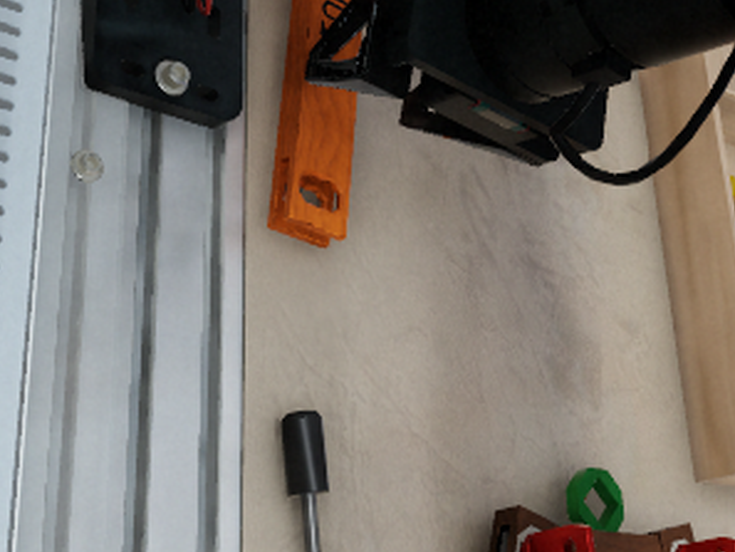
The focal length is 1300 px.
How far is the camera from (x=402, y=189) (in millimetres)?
620

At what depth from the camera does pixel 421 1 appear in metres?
0.456

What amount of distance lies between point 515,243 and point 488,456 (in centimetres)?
11.5

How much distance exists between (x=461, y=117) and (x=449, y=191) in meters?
0.152

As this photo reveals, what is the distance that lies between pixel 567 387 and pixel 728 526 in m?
0.137

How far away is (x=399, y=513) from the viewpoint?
0.565m

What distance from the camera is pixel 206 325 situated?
0.542 meters

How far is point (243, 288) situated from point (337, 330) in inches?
1.91

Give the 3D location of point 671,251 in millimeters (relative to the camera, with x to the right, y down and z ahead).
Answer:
(175, -13, 738)

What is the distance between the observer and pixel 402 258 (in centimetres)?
60.8

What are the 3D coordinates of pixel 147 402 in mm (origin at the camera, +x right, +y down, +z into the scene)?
(-82, 47, 513)

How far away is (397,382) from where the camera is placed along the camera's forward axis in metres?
0.585

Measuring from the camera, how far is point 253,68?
0.581 metres

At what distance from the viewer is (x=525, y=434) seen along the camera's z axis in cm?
62.8
